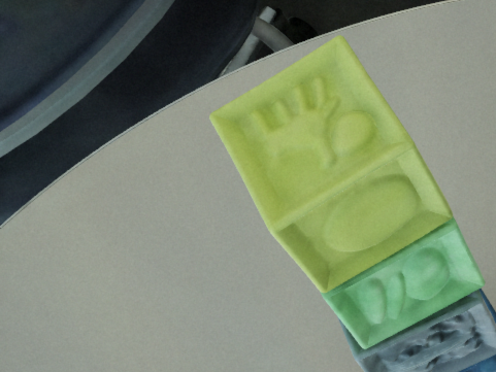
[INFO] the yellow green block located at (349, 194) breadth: 53 mm
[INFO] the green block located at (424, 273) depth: 461 mm
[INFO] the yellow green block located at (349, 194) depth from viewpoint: 411 mm
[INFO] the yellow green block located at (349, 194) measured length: 74 mm
